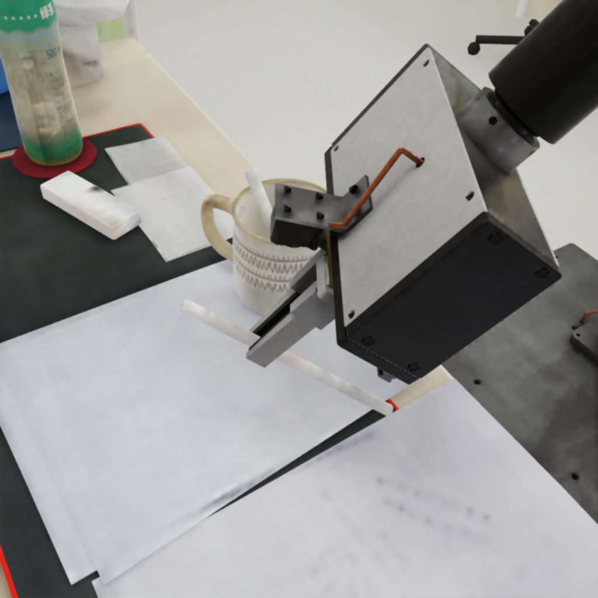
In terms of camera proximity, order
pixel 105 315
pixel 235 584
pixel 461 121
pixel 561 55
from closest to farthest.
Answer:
pixel 561 55
pixel 461 121
pixel 235 584
pixel 105 315

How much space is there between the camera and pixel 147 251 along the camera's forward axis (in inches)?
24.60

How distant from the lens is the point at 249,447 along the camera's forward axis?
1.560 ft

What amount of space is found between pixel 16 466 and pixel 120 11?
0.570 meters

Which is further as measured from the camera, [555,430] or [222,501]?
[555,430]

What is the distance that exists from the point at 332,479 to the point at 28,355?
0.251m

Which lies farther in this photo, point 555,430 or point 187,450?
point 555,430

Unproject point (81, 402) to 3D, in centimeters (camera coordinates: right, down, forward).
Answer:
(-15.7, 7.5, 49.6)

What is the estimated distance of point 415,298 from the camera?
0.268 meters

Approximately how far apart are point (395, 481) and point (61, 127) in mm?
476

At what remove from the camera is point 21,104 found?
66.3 cm

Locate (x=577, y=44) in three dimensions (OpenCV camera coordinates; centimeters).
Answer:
(10.6, -9.7, 26.1)

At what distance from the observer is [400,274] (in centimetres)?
27.2

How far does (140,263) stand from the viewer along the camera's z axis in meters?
0.613

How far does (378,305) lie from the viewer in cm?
27.5

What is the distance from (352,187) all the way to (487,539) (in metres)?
0.250

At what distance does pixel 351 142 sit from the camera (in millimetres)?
371
